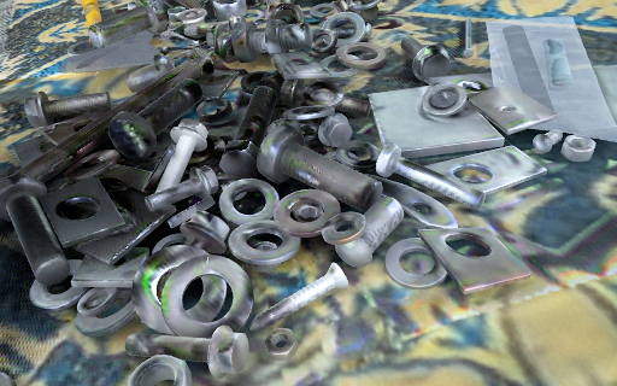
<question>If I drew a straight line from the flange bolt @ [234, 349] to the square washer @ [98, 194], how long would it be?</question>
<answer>about 8.7 cm</answer>
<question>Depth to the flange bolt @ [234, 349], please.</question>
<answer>about 13.2 cm</answer>
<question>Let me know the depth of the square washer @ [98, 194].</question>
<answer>about 18.8 cm</answer>
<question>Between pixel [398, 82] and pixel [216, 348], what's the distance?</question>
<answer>about 14.8 cm</answer>
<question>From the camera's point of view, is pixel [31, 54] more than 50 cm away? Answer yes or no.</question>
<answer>no</answer>
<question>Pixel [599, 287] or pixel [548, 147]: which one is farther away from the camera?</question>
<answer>pixel [548, 147]</answer>
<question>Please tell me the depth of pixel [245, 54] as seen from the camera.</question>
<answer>about 25.0 cm</answer>
